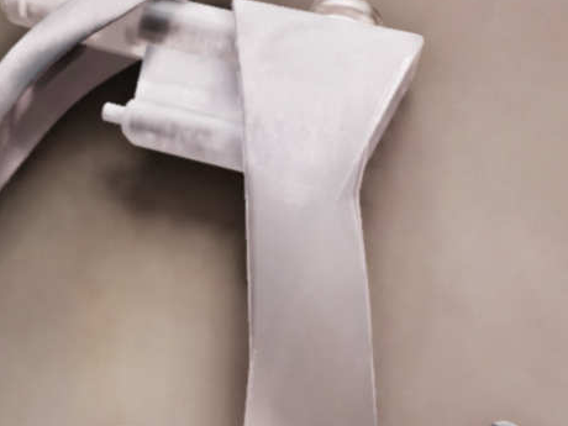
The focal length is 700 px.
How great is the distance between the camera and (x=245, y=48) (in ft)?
0.45

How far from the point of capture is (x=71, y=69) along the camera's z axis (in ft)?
0.51

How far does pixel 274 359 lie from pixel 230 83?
5.6cm

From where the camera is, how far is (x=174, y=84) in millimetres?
141

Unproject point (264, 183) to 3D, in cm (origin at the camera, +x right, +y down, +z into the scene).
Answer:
(-0.4, -0.5, 12.9)

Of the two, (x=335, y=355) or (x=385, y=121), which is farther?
(x=385, y=121)

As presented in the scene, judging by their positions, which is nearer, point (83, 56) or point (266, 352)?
point (266, 352)

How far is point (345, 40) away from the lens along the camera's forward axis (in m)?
0.14

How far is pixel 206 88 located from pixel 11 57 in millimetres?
38

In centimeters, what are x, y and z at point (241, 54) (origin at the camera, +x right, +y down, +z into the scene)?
(-0.8, -3.1, 13.7)

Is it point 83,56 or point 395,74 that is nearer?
point 395,74

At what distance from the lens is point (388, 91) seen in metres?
0.13

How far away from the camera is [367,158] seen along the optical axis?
148 mm

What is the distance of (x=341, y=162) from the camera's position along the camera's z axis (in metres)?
0.13

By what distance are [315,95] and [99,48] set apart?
5.0cm

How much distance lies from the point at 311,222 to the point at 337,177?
0.01 meters

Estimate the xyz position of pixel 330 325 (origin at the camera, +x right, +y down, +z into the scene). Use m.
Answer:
(0.008, 0.019, 0.121)

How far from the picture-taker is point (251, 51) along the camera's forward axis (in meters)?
0.14

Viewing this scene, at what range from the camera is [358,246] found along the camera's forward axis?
125mm
